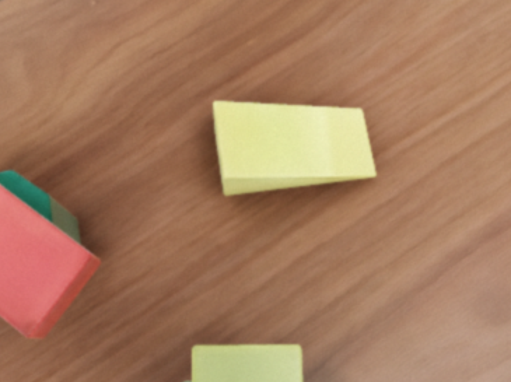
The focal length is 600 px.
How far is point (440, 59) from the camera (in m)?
0.252
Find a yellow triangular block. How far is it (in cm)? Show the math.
Pixel: (255, 160)
Edges: (289, 105), (299, 186)
Apparent size = sqrt((299 - 289)^2 + (186 - 105)^2) = 82 px
Physical size: about 3.1 cm
Distance from the camera = focal length * physical size / apparent size = 600 * 3.1 / 82 = 22.7 cm
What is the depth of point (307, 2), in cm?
26.2
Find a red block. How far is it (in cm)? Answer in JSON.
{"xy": [37, 260], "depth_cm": 17.5}
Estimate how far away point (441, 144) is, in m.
0.240
